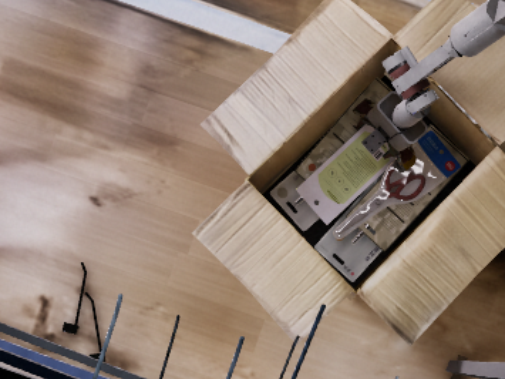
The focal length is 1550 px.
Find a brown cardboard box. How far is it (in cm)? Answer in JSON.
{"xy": [434, 264], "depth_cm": 238.3}
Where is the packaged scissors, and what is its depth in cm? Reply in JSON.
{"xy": [396, 181], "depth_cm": 263.8}
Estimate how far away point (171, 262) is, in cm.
276.9
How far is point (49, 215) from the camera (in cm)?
278.3
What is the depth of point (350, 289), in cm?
235.5
